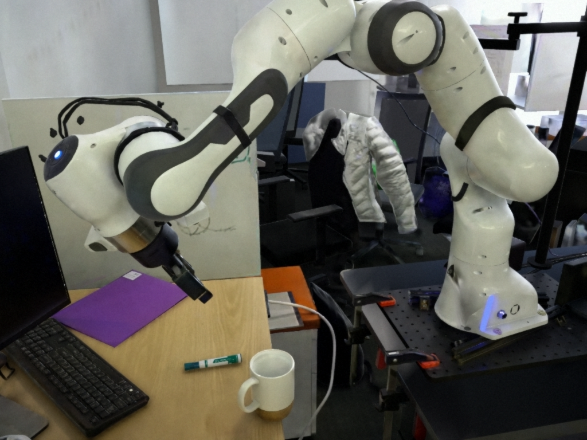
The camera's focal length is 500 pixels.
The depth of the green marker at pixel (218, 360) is 1.15 m.
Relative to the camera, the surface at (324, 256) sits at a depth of 2.41 m.
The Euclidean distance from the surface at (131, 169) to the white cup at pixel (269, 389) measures 0.54 m.
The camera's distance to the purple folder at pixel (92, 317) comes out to 1.33 m.
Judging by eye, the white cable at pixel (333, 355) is 1.74 m from the camera.
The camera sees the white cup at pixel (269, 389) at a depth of 0.96 m.
